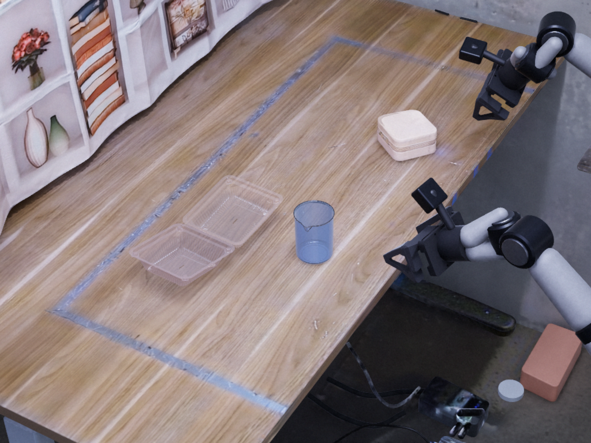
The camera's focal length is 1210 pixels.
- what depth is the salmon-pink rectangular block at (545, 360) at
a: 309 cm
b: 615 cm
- a: 309 cm
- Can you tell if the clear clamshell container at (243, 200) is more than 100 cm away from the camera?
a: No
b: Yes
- b: Yes
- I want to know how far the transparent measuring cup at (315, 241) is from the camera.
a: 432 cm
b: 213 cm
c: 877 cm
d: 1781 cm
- b: 213 cm
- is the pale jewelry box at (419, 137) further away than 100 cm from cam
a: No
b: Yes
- b: Yes
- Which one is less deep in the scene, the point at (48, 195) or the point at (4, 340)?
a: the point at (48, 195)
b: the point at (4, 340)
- b: the point at (4, 340)
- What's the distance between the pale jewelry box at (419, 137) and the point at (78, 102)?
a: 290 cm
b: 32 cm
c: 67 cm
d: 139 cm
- c: 67 cm
